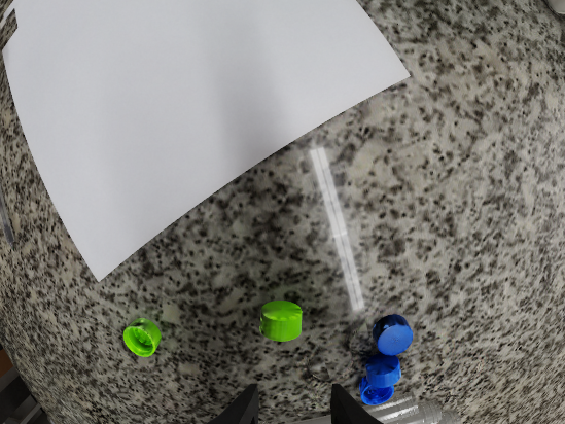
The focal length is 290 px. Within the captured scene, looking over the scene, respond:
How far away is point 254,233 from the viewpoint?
0.463 feet

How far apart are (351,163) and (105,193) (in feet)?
0.43

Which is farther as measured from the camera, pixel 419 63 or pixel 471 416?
pixel 471 416

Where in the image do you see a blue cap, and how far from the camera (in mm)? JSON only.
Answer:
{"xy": [390, 331], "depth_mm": 135}

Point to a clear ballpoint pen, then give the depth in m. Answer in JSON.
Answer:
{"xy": [2, 218], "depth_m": 0.143}

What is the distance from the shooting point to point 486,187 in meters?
0.13

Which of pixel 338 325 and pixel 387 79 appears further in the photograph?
pixel 338 325

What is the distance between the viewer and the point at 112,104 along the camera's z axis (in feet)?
0.43

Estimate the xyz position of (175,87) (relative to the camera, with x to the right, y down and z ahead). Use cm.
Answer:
(-5.4, -6.3, 12.9)

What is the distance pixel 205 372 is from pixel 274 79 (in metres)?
0.17

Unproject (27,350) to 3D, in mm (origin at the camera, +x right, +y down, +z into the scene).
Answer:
(-242, 121, 171)

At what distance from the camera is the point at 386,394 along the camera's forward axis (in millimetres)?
145

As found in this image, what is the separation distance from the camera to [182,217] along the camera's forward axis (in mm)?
142

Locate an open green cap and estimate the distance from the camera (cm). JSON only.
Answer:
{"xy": [145, 337], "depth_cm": 15.4}

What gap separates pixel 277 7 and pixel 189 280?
150 millimetres

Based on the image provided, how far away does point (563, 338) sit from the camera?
14.2cm

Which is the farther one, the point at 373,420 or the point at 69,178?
the point at 69,178

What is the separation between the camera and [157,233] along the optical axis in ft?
0.46

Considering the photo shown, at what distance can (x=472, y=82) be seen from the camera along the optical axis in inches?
4.80

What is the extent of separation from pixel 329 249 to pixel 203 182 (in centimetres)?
7.0
